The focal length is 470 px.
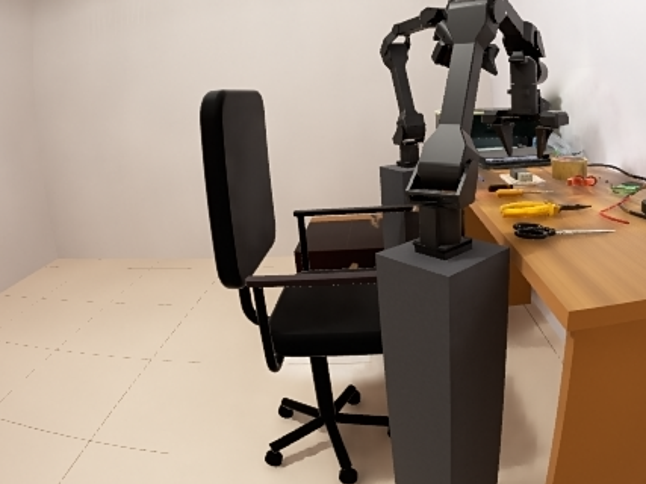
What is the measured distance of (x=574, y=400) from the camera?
1.559ft

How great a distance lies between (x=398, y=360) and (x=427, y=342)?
8.5cm

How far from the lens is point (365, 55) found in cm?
253.4

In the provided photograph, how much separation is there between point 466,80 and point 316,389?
92.7cm

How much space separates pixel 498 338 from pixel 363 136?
2.156 metres

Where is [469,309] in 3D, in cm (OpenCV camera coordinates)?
(19.6, 9.5, 60.8)

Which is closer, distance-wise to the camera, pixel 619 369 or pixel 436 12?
pixel 619 369

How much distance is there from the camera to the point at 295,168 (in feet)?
9.166

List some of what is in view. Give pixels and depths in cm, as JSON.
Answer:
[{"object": "chair", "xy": [330, 328], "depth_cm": 101.4}]

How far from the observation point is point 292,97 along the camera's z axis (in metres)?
2.664

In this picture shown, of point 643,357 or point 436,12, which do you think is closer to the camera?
point 643,357

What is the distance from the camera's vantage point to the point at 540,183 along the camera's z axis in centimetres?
99.5

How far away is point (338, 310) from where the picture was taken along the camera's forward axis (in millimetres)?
1096

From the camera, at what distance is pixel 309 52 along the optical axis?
2569 mm

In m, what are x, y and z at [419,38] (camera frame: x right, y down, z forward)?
(0.534, -1.172, 2.463)

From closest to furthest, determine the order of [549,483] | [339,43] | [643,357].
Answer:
1. [643,357]
2. [549,483]
3. [339,43]

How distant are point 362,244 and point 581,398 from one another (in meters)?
1.318

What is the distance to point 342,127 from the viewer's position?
2.683m
